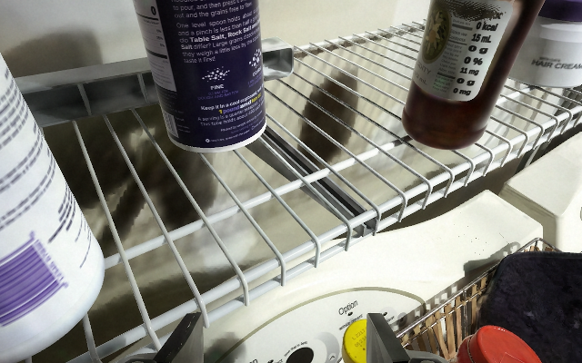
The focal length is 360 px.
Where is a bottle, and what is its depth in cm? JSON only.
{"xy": [476, 33], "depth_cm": 22.9}
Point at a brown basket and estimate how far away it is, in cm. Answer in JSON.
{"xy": [430, 326], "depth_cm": 40.9}
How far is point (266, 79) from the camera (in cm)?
38.7
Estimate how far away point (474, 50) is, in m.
0.236
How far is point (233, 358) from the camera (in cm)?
33.5
